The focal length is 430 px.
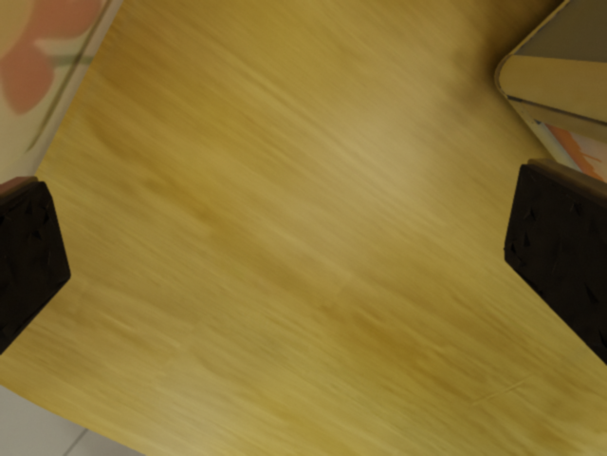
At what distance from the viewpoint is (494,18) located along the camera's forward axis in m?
0.254

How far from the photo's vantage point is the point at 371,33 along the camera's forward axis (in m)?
0.256

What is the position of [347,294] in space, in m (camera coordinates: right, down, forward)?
(0.033, 0.050, 0.328)

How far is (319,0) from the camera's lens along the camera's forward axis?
0.813 ft

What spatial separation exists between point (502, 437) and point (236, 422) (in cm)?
24.1

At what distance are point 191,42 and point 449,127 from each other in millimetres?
168

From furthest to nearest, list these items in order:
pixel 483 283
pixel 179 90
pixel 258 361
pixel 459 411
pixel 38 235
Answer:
pixel 459 411, pixel 258 361, pixel 483 283, pixel 179 90, pixel 38 235

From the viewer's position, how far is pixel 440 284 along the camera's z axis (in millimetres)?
327

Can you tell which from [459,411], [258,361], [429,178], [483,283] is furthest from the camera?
[459,411]

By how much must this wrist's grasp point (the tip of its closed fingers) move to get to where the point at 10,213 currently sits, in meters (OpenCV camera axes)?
(-0.048, -0.001, -0.017)

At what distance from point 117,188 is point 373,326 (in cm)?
21.4

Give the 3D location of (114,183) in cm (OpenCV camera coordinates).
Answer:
(-12.6, -2.9, 28.9)

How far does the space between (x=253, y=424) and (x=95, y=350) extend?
148 millimetres

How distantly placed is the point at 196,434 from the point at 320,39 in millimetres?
338

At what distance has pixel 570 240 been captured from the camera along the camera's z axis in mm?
73

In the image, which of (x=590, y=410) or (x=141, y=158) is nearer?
(x=141, y=158)

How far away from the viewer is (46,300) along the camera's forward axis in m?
0.085

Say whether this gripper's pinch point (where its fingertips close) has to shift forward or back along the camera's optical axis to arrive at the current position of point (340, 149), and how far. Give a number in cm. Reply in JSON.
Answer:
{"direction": "forward", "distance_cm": 19.1}

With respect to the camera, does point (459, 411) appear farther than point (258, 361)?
Yes

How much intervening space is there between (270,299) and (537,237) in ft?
0.856

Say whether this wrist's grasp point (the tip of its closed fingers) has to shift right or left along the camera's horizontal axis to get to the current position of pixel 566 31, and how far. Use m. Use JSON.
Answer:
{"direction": "right", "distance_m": 0.135}

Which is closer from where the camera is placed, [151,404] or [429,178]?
[429,178]

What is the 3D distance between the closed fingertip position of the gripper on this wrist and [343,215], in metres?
0.213

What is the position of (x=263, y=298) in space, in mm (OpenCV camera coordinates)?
(-31, 54, 328)

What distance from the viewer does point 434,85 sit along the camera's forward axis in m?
0.268

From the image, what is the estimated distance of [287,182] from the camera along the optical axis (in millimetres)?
292

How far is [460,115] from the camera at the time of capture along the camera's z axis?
0.276m
